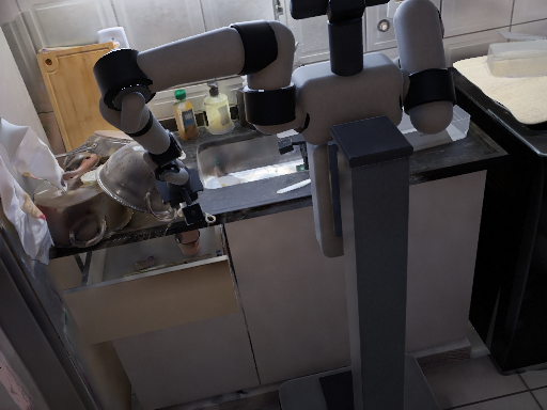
**Question:** When you look at this picture and think about how far things are from the camera, which would you say is nearer, the point at (188, 47) or the clear bin near (511, 63)?
**Answer:** Of the two, the point at (188, 47) and the clear bin near (511, 63), the one nearest the camera is the point at (188, 47).

**Question:** When you look at this picture and think about how far things are from the camera, which would you say is nearer, the point at (349, 117) or the beige drying mat near (525, 103)?
**Answer:** Of the two, the point at (349, 117) and the beige drying mat near (525, 103), the one nearest the camera is the point at (349, 117).

**Question:** When you look at this picture and think about how far things are from the camera, which would you say is nearer, the point at (259, 128) or the yellowish soap pump bottle near (223, 117)?
**Answer:** Of the two, the point at (259, 128) and the yellowish soap pump bottle near (223, 117), the one nearest the camera is the point at (259, 128).

**Question:** camera to the point at (124, 293) distance pls
**Answer:** The point at (124, 293) lies at roughly 1.3 m from the camera.

**Question:** Estimate depth: the point at (470, 199).
**Answer:** The range from the camera to the point at (470, 199) is 1.6 m.

**Question:** In this picture, how far from the camera is the point at (419, 194)?
**Answer:** The point at (419, 194) lies at roughly 1.5 m from the camera.

**Question:** depth from camera for the point at (235, 147)
**Answer:** The distance between the camera and the point at (235, 147) comes out to 1.8 m.

